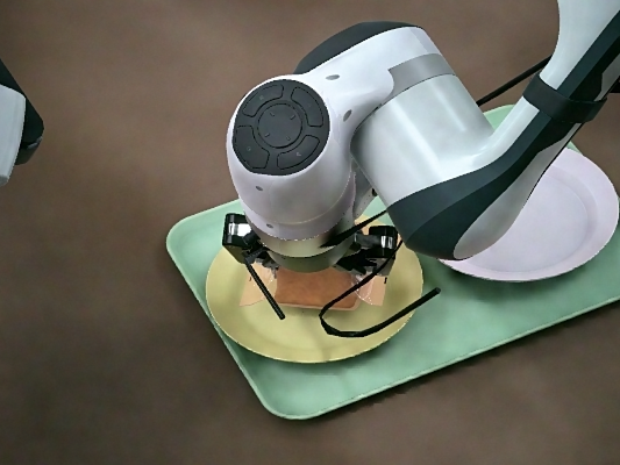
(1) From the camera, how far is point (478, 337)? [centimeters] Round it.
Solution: 187 centimetres
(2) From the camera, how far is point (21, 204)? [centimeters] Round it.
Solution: 202 centimetres
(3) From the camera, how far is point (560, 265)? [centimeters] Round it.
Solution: 191 centimetres
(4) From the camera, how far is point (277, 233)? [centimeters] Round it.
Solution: 165 centimetres
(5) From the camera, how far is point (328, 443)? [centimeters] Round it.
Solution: 180 centimetres
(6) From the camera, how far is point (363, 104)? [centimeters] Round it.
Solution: 157 centimetres
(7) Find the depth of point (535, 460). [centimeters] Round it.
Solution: 177 centimetres
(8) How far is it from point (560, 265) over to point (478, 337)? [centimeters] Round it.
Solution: 10 centimetres
